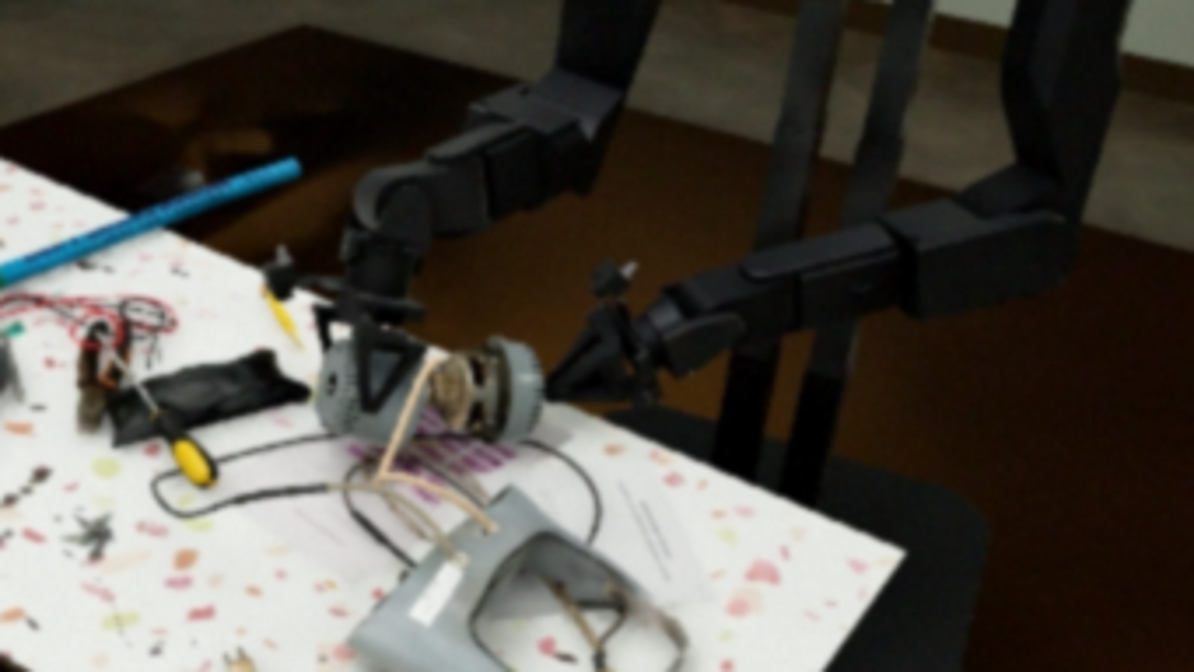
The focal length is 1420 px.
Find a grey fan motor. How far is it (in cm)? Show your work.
Position in the image: (495, 393)
Edge pixels: (478, 437), (493, 336)
Size in the image = √((493 - 478)² + (437 - 336)²) = 102 px
Physical size ≈ 9.7 cm
Depth = focal length × physical size / size in the image = 1420 × 9.7 / 102 = 135.0 cm
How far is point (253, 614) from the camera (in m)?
1.164
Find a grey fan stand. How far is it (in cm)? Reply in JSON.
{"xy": [439, 617], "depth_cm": 107.4}
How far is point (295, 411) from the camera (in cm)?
140.2
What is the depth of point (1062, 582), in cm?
235.4
